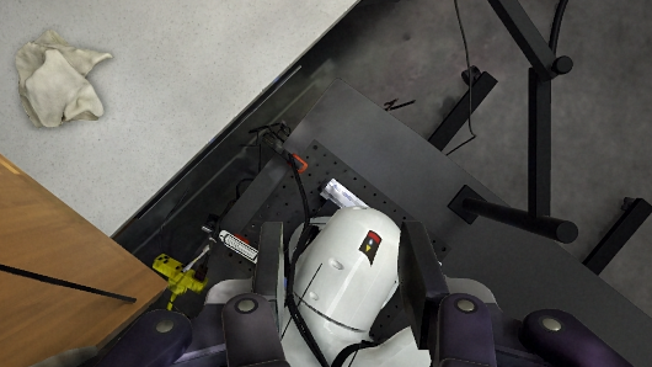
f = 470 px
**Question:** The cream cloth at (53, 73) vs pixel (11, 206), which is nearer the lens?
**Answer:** pixel (11, 206)

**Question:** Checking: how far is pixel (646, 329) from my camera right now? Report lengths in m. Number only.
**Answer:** 0.982

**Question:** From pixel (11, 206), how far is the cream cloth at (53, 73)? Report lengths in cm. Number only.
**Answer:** 61.4

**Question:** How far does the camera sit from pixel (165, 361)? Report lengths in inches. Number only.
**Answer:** 4.0

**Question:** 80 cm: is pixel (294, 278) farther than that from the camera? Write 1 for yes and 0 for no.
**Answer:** 0

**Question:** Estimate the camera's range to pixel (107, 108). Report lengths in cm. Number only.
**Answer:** 87.5

